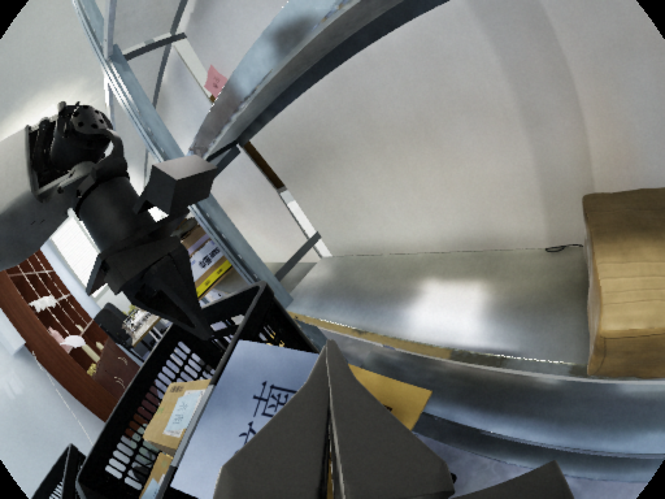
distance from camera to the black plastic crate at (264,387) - 27.6 centimeters
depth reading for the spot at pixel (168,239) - 18.9 centimeters
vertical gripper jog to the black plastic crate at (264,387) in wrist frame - down 17.0 centimeters
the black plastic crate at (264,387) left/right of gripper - left
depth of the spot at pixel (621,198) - 19.1 centimeters
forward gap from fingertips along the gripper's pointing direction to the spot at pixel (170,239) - 9.6 centimeters
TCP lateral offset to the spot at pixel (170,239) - left 12.8 centimeters
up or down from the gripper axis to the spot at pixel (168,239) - up
